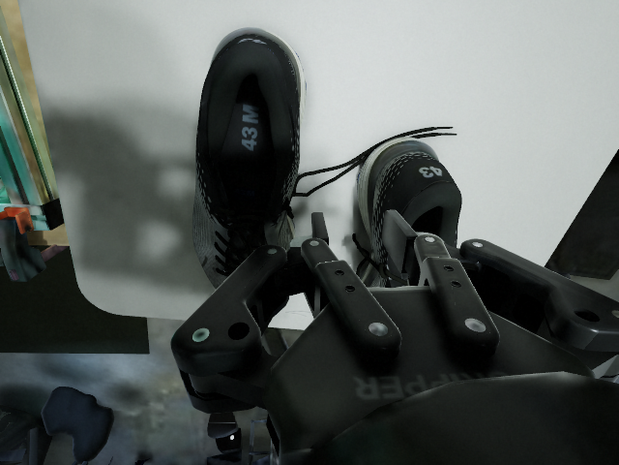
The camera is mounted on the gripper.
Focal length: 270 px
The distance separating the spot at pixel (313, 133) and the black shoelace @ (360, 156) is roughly 0.055 meters.
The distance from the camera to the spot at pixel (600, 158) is 0.317 meters.
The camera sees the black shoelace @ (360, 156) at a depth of 0.292 meters.
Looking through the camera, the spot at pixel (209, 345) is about 0.073 meters away.
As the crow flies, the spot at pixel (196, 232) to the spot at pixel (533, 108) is 0.368 meters.
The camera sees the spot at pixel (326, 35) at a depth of 0.247 meters.
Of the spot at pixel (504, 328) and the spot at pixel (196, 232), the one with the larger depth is the spot at pixel (196, 232).
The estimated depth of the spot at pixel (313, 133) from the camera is 0.283 meters.
